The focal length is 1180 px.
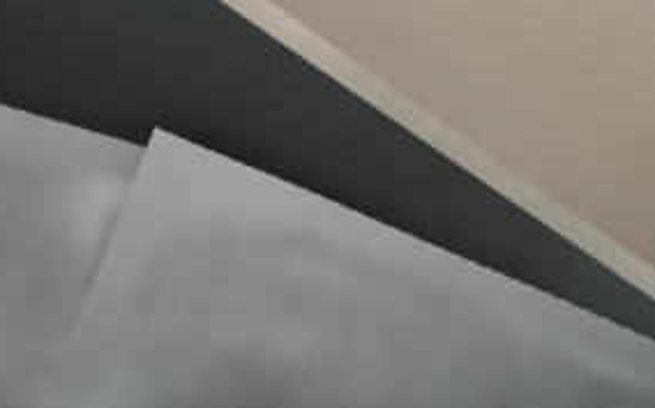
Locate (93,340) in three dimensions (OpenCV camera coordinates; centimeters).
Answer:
(-4.2, 2.4, 22.1)

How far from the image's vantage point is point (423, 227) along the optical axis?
211mm

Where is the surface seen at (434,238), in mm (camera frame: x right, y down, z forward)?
(19, 6, 211)

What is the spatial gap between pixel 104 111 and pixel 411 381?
7.3cm

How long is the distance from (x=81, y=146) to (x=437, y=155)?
62 millimetres

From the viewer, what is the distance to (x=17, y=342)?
225mm

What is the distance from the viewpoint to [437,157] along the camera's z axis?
207mm

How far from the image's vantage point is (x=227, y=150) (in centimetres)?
21.1

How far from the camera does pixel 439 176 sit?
0.681 ft

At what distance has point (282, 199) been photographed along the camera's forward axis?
20.8 cm

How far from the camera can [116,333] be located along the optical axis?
22.0 centimetres

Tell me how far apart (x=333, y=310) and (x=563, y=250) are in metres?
0.043

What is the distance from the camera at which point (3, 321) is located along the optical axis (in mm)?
224

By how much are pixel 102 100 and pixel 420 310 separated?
0.067 metres

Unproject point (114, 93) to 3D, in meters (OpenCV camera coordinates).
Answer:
(-0.037, -0.019, 0.210)

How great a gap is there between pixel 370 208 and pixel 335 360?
0.029 metres

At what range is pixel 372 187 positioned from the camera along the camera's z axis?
21.0 cm
